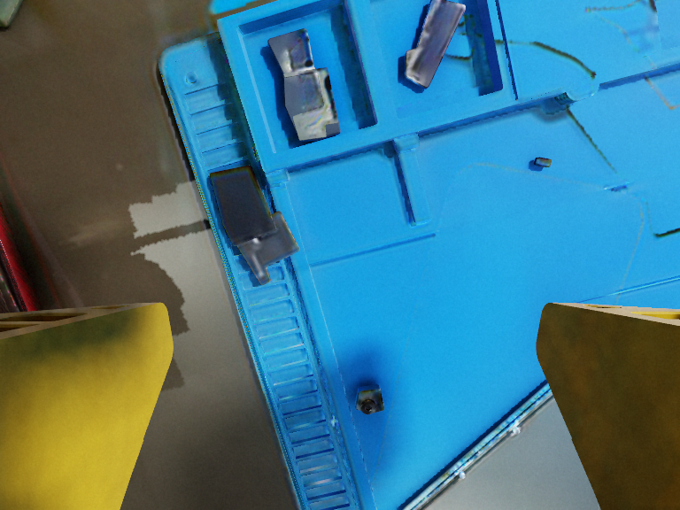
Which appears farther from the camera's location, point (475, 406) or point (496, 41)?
point (475, 406)

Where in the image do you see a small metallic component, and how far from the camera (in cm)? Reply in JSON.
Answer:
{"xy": [445, 17], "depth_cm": 12.1}

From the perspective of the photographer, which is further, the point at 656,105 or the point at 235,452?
the point at 235,452

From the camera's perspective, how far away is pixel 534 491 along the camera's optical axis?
14.9cm

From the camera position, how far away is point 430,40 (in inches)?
4.82

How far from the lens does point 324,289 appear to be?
142mm

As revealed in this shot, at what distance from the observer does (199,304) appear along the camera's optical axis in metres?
0.146

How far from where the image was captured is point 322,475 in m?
0.156

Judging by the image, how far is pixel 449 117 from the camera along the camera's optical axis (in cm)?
12.2

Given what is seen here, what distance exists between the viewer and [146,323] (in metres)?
0.082

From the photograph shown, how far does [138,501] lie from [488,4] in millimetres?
224

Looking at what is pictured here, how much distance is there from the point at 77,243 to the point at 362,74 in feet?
0.390

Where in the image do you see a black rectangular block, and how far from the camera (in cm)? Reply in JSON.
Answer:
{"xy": [270, 235], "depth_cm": 13.5}

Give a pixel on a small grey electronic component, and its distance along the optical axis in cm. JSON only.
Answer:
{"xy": [297, 73], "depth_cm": 12.3}

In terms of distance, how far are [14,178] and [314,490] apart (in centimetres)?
16.4

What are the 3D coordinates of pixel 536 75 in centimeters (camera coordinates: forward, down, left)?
(12.0, -5.5, -6.1)

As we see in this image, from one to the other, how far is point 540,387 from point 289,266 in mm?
105

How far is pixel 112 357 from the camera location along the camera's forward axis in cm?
6.9

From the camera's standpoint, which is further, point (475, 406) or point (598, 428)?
point (475, 406)

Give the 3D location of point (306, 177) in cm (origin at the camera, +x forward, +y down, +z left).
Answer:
(13.4, -2.7, 1.1)
